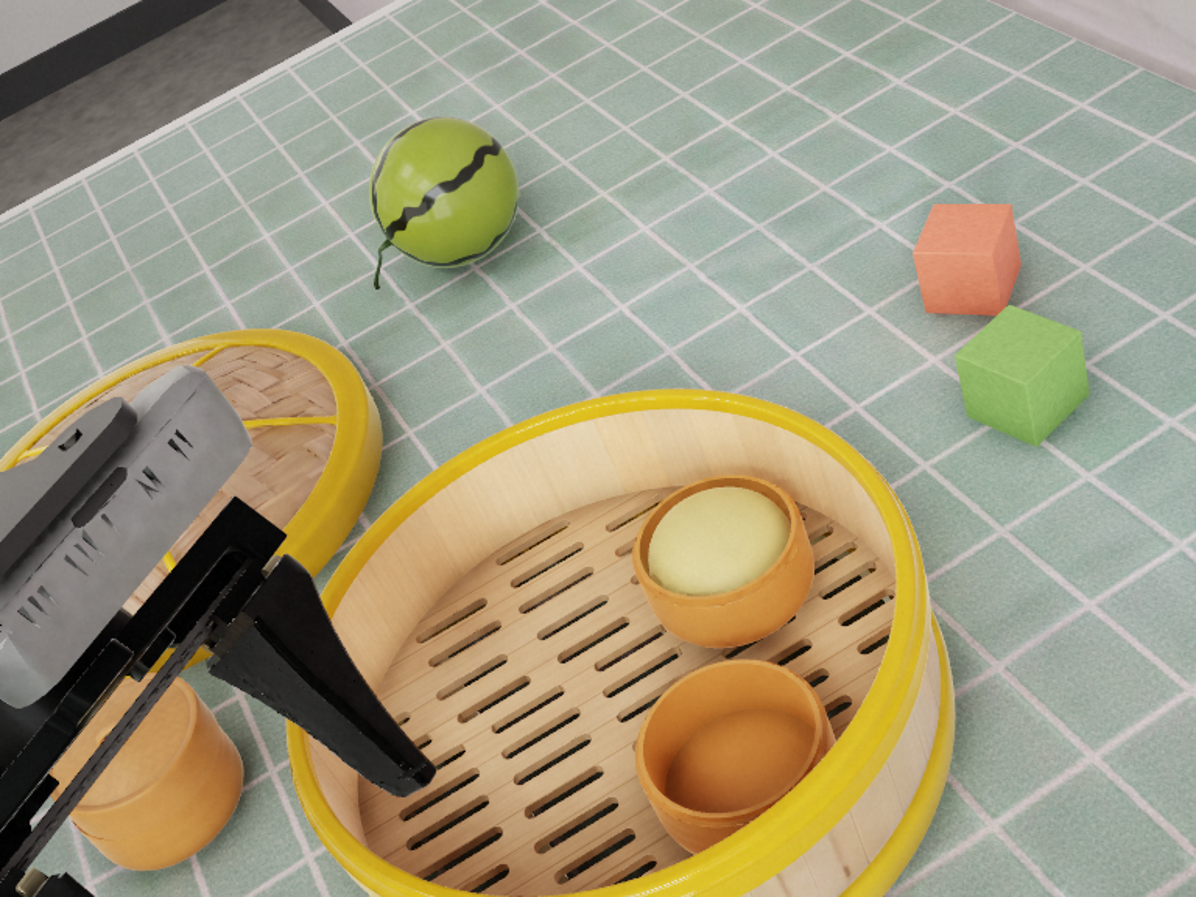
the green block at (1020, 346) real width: 5.2 centimeters
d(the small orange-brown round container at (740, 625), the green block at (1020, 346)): 15.8 centimeters
